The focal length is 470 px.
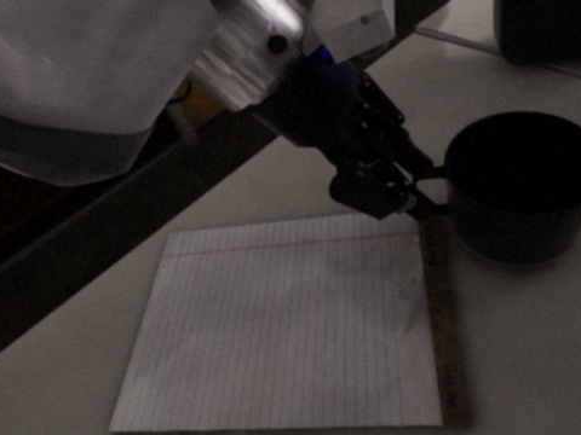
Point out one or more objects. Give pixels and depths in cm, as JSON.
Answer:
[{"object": "white notepad", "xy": [301, 290], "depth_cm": 44.7}, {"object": "black cup", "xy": [533, 207], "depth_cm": 44.6}]

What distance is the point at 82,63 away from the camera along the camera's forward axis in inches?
7.22

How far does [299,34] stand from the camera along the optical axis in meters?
0.301

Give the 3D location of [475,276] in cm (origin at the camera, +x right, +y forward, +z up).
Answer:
(16.9, 41.7, -5.4)

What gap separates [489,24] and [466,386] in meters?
0.552

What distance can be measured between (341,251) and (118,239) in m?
1.872

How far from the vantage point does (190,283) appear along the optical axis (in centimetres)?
48.8

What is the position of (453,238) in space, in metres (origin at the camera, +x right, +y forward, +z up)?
(0.160, 0.449, -0.021)

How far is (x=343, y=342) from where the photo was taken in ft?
1.318

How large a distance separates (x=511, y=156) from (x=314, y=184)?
216mm

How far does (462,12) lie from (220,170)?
5.537 feet

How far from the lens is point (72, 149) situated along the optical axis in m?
0.193

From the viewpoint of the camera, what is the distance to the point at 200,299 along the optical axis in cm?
47.2

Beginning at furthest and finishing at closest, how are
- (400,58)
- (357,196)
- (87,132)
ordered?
1. (400,58)
2. (357,196)
3. (87,132)

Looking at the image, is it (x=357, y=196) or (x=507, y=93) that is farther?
(x=507, y=93)

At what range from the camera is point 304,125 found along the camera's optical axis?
33.0 cm

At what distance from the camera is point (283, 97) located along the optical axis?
31.5 centimetres

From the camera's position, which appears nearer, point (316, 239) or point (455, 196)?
point (455, 196)
